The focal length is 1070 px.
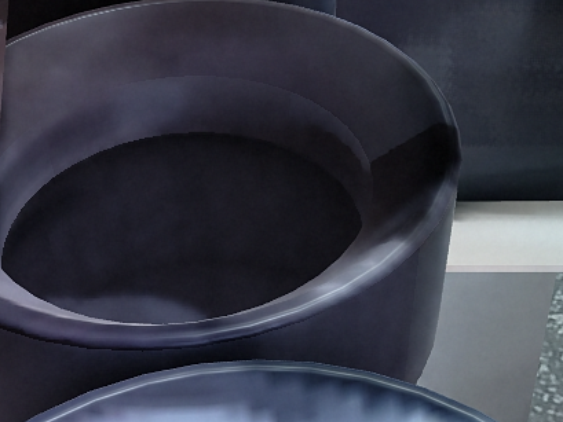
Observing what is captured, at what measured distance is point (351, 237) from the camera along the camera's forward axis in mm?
192

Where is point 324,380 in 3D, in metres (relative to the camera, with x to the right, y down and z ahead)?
(0.005, 0.019, 0.118)

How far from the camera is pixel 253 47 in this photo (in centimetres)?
18.1

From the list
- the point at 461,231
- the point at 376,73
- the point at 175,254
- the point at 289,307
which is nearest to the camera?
the point at 289,307

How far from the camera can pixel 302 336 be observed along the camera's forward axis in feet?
0.419

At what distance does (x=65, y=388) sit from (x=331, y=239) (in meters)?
0.079

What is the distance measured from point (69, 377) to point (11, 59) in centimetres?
6.6

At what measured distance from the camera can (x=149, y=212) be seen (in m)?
0.205

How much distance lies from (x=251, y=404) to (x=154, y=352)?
1.3 cm

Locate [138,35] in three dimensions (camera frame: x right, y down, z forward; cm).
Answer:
(-2.4, -3.0, 18.2)

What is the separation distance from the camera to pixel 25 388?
13.3 centimetres

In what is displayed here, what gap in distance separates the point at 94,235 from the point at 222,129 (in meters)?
0.034

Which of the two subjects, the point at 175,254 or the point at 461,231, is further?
the point at 461,231

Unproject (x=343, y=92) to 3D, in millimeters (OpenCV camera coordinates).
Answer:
(10, -19, 172)

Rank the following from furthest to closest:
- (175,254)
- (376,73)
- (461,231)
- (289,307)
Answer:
(461,231) → (175,254) → (376,73) → (289,307)

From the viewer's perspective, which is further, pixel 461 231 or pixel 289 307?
pixel 461 231

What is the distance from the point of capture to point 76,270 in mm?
202

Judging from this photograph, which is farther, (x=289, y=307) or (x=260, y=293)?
(x=260, y=293)

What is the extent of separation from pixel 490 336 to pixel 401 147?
44.92 inches

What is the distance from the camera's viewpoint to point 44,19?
194 millimetres

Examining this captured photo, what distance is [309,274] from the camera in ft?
0.683

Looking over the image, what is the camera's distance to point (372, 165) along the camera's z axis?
0.528ft

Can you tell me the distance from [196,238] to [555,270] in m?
0.190
